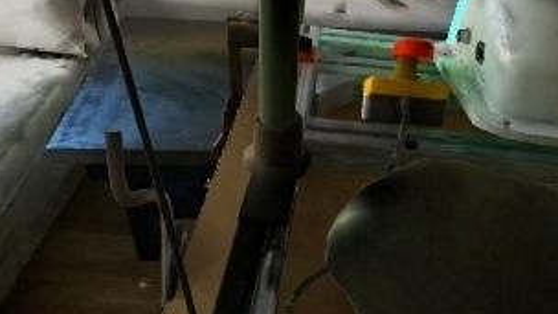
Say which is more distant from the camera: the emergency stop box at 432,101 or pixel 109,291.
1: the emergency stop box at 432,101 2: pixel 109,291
2: pixel 109,291

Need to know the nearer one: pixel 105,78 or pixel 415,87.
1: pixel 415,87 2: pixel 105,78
1: pixel 415,87

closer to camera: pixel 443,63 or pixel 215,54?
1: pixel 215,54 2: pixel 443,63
2: pixel 443,63

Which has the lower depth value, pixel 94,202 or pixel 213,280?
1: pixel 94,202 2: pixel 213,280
2: pixel 213,280

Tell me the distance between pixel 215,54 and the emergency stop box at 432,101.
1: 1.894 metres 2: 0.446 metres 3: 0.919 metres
3: 0.919 metres

